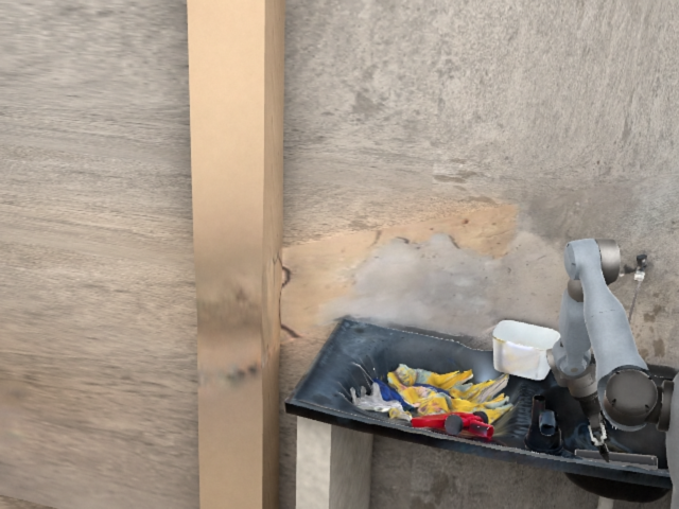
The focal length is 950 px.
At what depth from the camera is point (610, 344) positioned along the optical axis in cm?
196.5

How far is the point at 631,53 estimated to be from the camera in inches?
93.80

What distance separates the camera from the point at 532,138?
8.304ft

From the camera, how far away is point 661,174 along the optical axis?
2.47m

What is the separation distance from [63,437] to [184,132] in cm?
130.3

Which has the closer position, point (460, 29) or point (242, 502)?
point (460, 29)

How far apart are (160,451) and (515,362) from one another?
134.5cm

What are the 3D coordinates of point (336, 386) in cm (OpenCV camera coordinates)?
(-0.7, 35.6, 255.0)

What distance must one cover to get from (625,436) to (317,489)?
879mm

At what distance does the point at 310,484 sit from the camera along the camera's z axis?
8.439ft

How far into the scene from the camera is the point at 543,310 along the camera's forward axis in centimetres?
270.3

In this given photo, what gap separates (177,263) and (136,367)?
0.45 m

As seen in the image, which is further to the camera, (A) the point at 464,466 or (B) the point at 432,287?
(A) the point at 464,466

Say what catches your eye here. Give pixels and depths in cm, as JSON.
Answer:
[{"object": "yellow floral cloth", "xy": [465, 396], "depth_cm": 272.8}, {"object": "black plastic fitting", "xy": [542, 440], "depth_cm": 230.7}, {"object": "blue crumpled cloth", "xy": [389, 391], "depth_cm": 267.2}, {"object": "red vacuum floor nozzle", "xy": [476, 423], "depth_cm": 239.2}, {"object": "white work glove", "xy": [364, 400], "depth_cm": 258.4}, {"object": "white plastic tub", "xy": [509, 344], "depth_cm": 262.1}]

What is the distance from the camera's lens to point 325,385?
254.4 cm

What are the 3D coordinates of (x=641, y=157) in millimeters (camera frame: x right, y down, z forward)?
(788, -253, 2467)

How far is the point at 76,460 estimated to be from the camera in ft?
11.26

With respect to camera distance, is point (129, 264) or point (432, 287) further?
point (129, 264)
